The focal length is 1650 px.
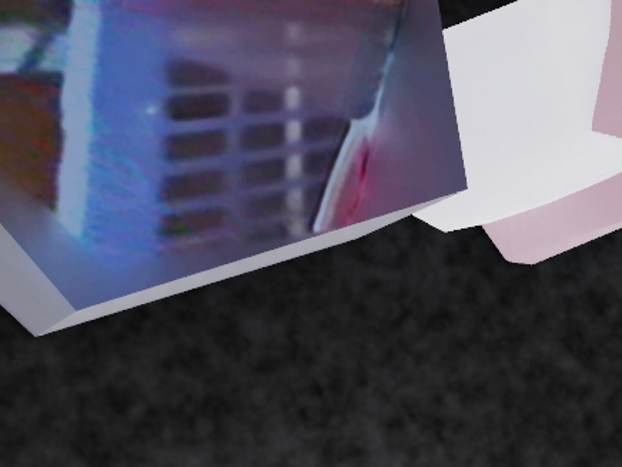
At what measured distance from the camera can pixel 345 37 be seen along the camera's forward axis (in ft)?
4.43

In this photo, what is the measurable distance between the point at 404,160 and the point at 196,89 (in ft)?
0.60

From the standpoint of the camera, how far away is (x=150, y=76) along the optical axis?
127.9 cm

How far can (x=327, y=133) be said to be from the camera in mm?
1331

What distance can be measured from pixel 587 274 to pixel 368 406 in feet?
0.95

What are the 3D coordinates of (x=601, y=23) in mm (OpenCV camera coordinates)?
(249, -180, 1418)

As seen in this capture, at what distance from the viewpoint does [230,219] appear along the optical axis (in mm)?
1290

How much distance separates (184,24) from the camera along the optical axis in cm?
129.5

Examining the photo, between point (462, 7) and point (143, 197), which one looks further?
point (462, 7)

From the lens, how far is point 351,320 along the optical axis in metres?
1.68

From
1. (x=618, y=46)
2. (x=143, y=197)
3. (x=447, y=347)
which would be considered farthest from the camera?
(x=447, y=347)

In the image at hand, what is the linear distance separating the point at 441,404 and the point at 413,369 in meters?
0.05

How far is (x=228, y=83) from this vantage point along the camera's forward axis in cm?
130.5

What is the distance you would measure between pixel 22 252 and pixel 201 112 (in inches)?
7.11

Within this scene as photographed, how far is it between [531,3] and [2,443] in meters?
0.63

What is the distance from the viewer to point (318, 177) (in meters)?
1.32

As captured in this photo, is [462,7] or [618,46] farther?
[462,7]

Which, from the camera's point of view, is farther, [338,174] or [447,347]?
[447,347]

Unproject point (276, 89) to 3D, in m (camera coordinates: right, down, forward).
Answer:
(-0.028, -0.115, 1.321)

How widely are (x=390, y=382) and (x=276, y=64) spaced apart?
469mm

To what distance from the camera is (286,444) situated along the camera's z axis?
1.63m

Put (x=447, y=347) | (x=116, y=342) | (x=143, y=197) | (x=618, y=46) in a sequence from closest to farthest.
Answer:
1. (x=143, y=197)
2. (x=618, y=46)
3. (x=116, y=342)
4. (x=447, y=347)

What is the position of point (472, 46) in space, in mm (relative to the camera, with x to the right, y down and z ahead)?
(151, -174, 1538)
